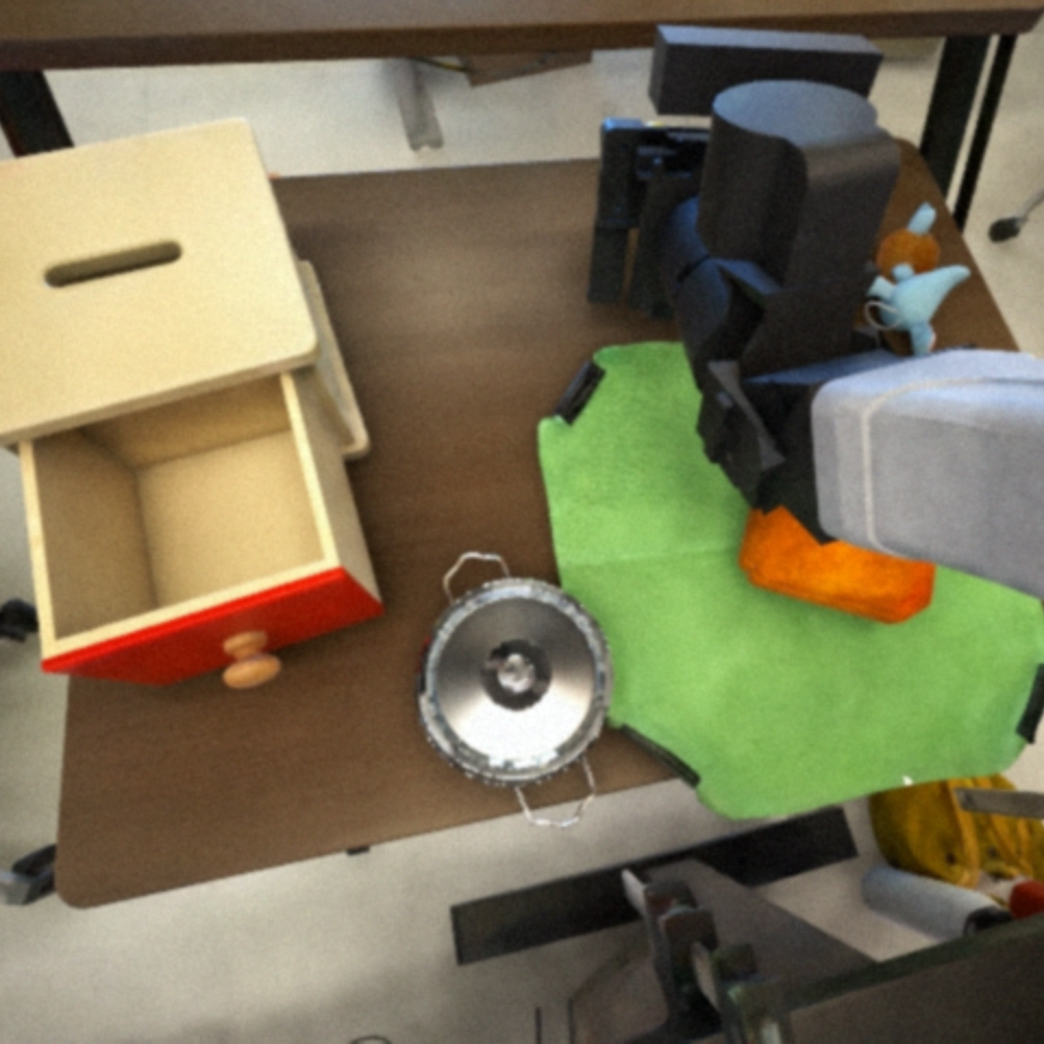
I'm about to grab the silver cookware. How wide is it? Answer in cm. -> 10 cm
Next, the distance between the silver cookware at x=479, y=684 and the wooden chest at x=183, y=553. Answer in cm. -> 18 cm
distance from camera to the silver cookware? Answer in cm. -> 31 cm
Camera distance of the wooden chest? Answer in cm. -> 34 cm
